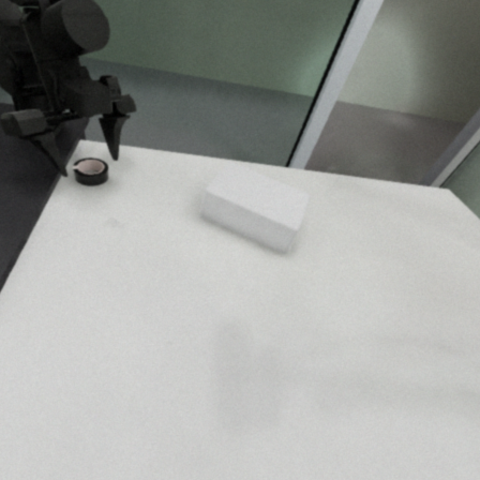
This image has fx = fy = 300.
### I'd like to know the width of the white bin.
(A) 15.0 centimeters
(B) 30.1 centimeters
(A) 15.0 centimeters

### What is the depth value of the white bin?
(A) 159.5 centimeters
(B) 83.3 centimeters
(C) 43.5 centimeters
(C) 43.5 centimeters

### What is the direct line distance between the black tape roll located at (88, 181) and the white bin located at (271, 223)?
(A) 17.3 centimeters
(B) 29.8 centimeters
(B) 29.8 centimeters

